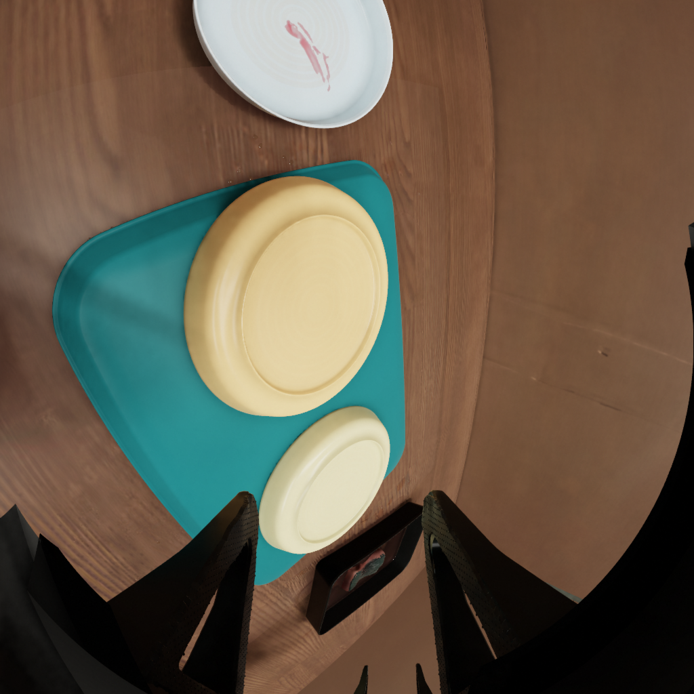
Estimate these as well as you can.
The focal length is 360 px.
Question: how much sideways and how much vertical for the gripper to target the dark tray near [329, 575]
A rough figure will do.
Answer: Left 1 in / down 15 in.

Question: Gripper needs to go left or right to reach the surface at [266, 182]?
Answer: Left.

Question: Needed: the hand-frame displacement taking the fingertips to the surface at [339, 290]. A rough figure will do.
Answer: Left 0 in / up 1 in / forward 7 in.

Question: Please say distance from gripper finger tip until the pale yellow plate near [345, 467]. A rough figure will do.
Answer: 10 in.

Question: Tell me how far the end effector's fingertips are from the surface at [370, 296]. A rough figure will do.
Answer: 8 in.

Question: wrist cam says up or down from the gripper axis for the surface at [266, 182]?
Answer: Up.

Question: Would the dark tray near [329, 575] remain out ahead of the end effector after it moves 3.2 in forward?
Answer: Yes.

